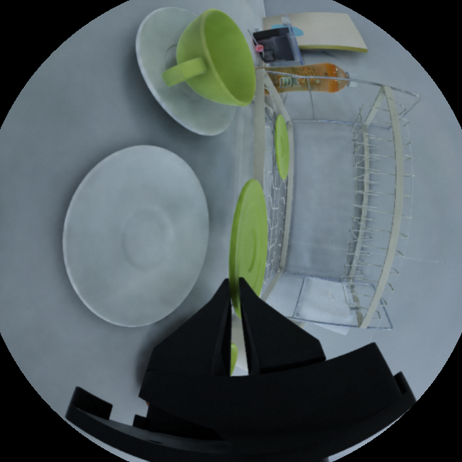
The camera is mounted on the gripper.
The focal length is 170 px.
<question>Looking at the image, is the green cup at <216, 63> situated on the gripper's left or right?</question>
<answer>The green cup at <216, 63>? left.</answer>
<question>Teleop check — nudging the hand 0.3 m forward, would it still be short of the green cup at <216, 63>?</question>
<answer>No</answer>
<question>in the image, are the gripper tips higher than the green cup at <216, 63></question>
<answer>No.</answer>
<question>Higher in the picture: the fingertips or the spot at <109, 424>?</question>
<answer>The fingertips are higher in the picture.</answer>
